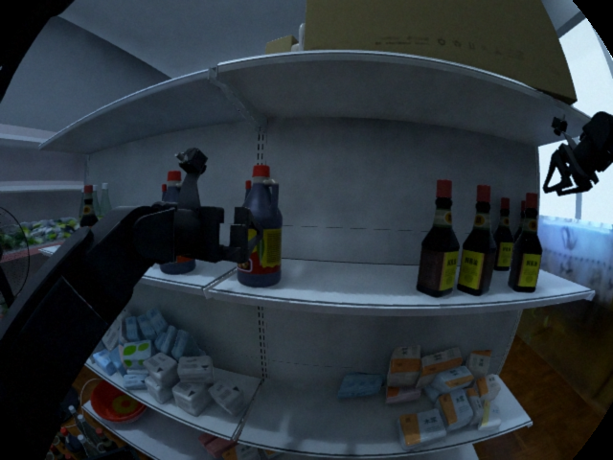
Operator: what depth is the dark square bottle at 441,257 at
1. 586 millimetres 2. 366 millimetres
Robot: 2.
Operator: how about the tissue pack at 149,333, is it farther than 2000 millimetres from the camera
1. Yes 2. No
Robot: 2.
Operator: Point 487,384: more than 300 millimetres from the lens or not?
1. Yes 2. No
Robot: 1.
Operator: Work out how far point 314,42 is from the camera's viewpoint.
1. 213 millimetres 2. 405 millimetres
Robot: 2.
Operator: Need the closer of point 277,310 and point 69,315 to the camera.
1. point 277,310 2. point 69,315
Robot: 2.
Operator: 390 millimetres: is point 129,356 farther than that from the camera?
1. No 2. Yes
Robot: 2.
